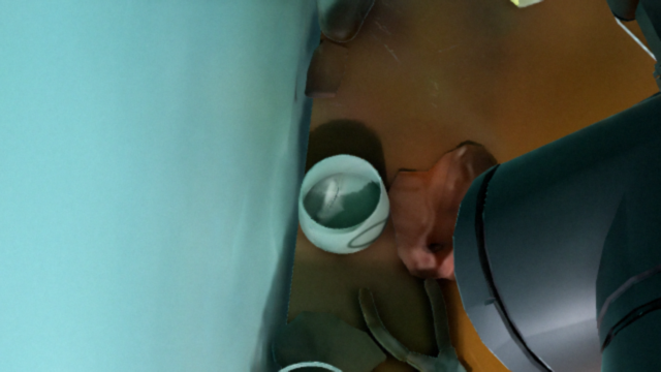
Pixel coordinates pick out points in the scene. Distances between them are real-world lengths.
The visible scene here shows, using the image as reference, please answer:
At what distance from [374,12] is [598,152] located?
0.553m

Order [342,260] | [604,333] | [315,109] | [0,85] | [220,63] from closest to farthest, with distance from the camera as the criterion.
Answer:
[0,85]
[604,333]
[220,63]
[342,260]
[315,109]

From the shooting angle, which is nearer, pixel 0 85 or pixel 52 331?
pixel 0 85

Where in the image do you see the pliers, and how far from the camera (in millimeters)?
(384, 337), 767 millimeters

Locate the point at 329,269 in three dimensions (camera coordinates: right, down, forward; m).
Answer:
(0.000, 0.056, 0.801)

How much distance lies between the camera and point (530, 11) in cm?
87.6

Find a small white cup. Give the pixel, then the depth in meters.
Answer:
(346,191), 0.822 meters

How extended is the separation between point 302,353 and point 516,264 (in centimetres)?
43.2

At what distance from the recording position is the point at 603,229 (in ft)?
1.110

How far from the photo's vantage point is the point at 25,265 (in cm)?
32.8

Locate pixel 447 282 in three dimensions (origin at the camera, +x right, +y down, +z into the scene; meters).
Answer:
(0.077, 0.064, 0.790)

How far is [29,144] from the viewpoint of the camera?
1.078 feet

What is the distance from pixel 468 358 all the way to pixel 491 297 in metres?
0.414

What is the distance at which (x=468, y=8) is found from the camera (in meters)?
0.882

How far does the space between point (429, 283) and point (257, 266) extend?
127mm

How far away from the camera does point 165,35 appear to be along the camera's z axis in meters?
0.475

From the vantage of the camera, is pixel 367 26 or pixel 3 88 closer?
pixel 3 88

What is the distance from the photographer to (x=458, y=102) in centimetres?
84.8

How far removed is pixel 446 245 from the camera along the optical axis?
0.787 metres
